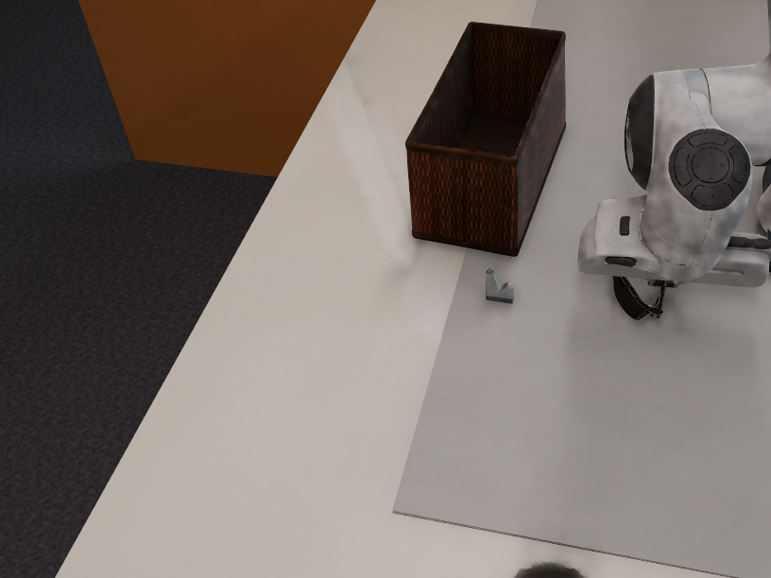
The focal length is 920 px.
Operator: Is the dark brown wooden bin at (466, 136) nearer the camera than the small grey bracket, or is it the reverse?
Robot: The small grey bracket.
